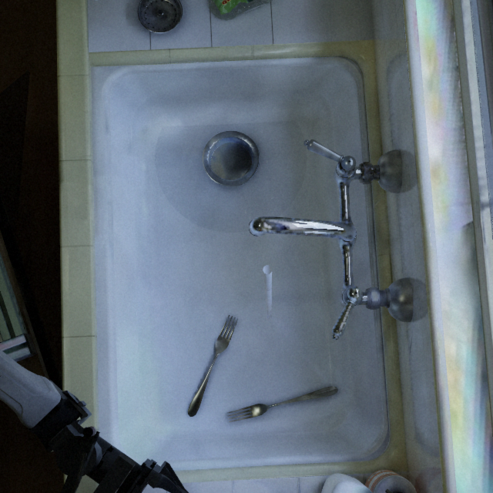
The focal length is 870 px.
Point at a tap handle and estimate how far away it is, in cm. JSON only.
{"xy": [314, 146], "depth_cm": 132.7}
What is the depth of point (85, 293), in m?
1.476
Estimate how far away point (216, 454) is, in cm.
149.0
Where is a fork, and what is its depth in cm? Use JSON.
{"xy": [257, 410], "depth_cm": 161.4}
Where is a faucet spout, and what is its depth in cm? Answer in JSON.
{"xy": [343, 230], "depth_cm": 132.8}
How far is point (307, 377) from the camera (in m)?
1.631
